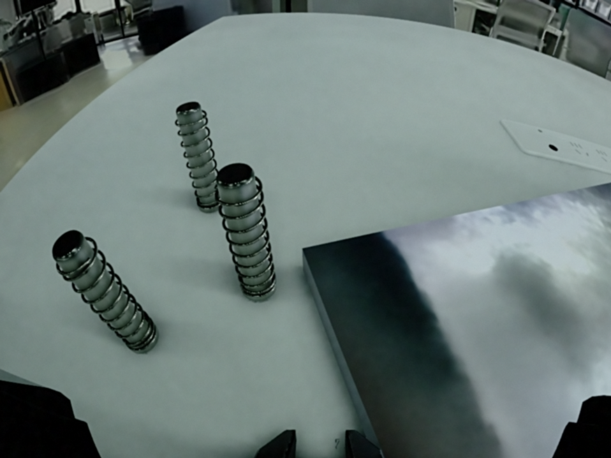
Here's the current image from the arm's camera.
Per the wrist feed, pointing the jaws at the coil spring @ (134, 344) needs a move up.
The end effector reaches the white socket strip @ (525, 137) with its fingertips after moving 182 mm to the right, 130 mm up and 174 mm forward.
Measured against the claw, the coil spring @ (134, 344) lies left.
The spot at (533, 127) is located 318 mm from the end effector's fingertips.
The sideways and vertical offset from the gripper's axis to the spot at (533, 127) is 206 mm to the right and 146 mm up.
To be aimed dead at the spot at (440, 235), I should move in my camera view up.
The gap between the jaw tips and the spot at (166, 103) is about 309 mm.
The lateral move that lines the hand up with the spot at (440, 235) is 53 mm to the right.
